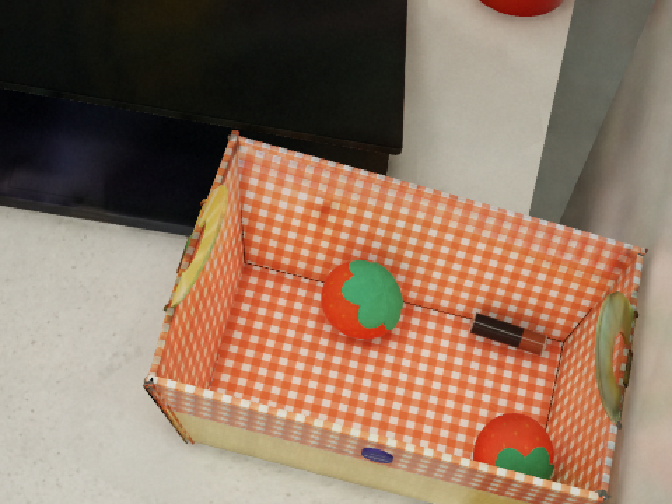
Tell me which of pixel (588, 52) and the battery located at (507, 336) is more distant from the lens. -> pixel (588, 52)
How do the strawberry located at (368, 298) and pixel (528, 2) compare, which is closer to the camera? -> the strawberry located at (368, 298)
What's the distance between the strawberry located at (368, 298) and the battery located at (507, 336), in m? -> 0.10 m
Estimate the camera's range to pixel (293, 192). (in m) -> 1.02 m
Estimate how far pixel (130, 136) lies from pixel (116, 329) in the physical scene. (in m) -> 0.14 m
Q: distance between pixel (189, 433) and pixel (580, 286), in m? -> 0.26 m
